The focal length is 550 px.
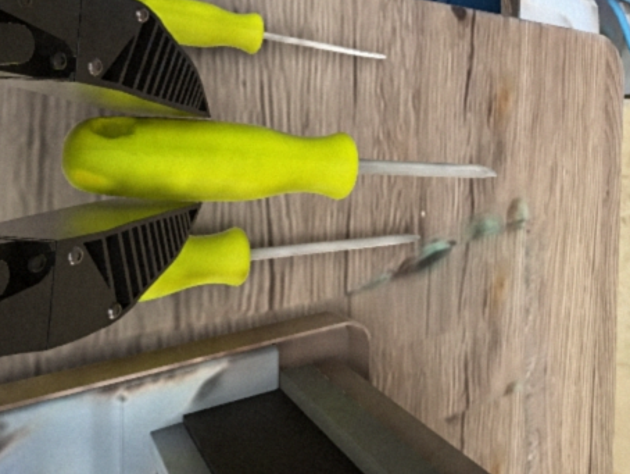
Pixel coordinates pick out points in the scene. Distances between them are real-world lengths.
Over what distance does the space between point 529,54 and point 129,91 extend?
0.917 ft

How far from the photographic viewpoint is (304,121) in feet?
0.90

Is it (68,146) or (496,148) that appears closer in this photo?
(68,146)

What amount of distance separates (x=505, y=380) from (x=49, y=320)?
30.7 cm

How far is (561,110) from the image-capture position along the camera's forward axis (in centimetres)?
35.3

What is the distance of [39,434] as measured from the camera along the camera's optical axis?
0.24 meters

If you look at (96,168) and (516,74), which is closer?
(96,168)

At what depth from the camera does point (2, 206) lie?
0.23m

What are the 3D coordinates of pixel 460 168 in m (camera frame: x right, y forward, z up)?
(0.061, 0.220, 0.028)

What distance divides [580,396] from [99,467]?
12.47 inches

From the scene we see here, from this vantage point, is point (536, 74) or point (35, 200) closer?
point (35, 200)

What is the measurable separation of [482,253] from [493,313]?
0.133 feet

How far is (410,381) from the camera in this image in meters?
0.33

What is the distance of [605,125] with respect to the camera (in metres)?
0.38

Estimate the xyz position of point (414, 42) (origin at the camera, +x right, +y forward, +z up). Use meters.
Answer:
(0.056, 0.291, 0.109)

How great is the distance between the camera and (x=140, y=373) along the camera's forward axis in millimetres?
236

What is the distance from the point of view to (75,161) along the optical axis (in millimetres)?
165

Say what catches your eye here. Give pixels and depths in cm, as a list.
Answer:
- yellow-green screwdriver [157, 150]: 16.9 cm
